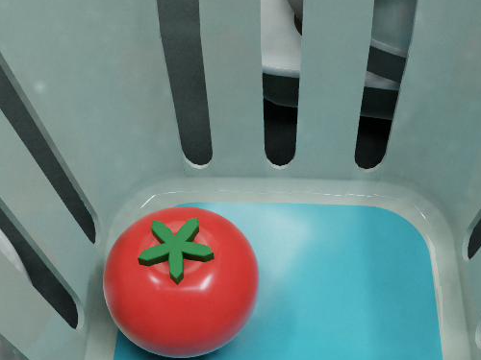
<question>I need the width of the toy tomato. Use m.</question>
<answer>0.045 m</answer>
